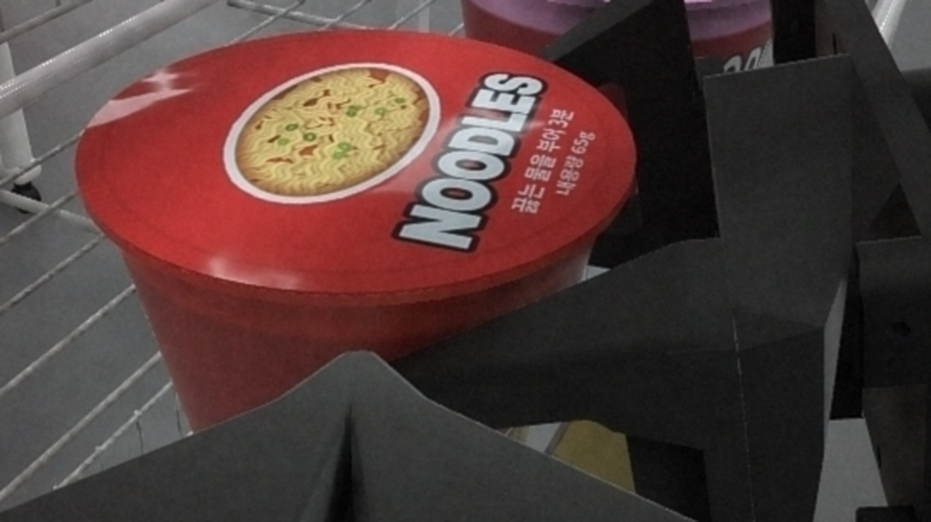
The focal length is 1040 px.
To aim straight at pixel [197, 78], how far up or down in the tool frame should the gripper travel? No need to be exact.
2 cm up

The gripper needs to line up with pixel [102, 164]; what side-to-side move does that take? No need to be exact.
4 cm left

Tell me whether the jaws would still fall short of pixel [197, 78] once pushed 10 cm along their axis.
no

